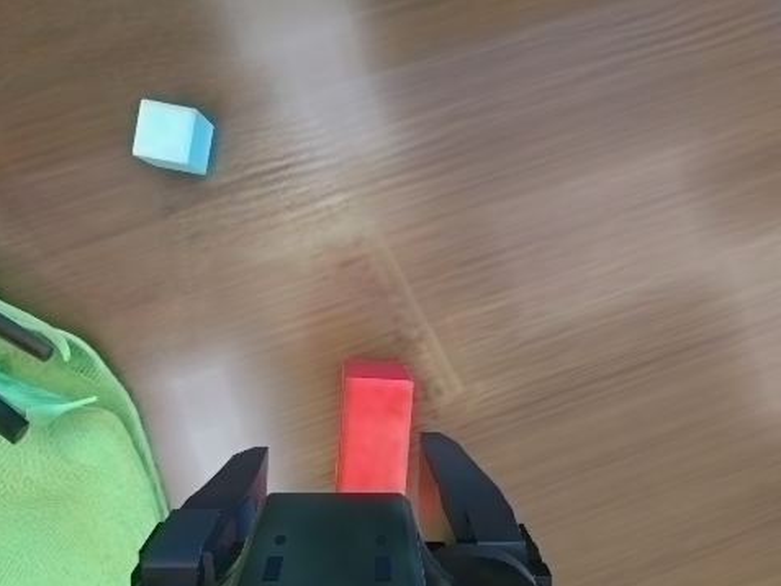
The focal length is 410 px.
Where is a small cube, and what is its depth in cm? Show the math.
Position in the image: (176, 130)
Endpoints: (167, 168), (178, 106)
Span in pixels = √((178 - 167)² + (168 - 106)²) = 63 px
Real span ≈ 2.7 cm
Depth = focal length × real span / span in pixels = 410 × 2.7 / 63 = 17.6 cm
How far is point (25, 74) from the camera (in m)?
0.186
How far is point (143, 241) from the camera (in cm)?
19.1
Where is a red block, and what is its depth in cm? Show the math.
Position in the image: (372, 459)
Endpoints: (340, 425), (408, 430)
Span in pixels = √((408 - 340)² + (430 - 425)²) = 68 px
Real span ≈ 2.9 cm
Depth = focal length × real span / span in pixels = 410 × 2.9 / 68 = 17.5 cm
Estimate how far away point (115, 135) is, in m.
0.189
